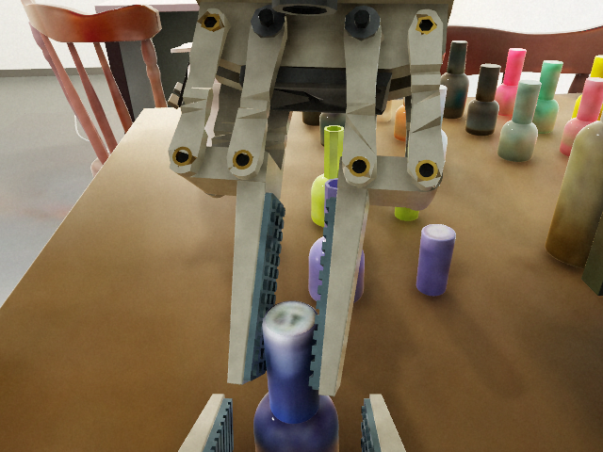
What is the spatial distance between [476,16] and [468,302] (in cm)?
140.2

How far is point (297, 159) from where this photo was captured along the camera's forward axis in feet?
1.405

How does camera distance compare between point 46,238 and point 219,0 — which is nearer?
point 219,0

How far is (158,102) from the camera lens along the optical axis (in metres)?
1.021

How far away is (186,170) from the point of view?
0.140 m

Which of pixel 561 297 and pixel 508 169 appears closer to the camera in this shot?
pixel 561 297

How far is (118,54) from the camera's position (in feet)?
5.780

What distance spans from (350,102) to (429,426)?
0.131 metres

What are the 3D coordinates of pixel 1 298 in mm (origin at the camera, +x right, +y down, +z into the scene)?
(-928, 223, 1511)

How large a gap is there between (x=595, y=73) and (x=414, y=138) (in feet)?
1.457

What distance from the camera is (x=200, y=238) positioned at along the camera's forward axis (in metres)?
0.315

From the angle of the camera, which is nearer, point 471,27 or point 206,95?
point 206,95

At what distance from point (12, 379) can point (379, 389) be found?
0.161 metres

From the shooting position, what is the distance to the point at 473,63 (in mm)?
663

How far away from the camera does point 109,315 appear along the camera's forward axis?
251 millimetres

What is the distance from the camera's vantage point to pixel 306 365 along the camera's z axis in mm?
139

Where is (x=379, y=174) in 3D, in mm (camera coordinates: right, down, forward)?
(22, -15, 136)

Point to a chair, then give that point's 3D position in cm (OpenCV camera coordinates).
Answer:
(73,28), at (-44.6, -38.7, 95.2)
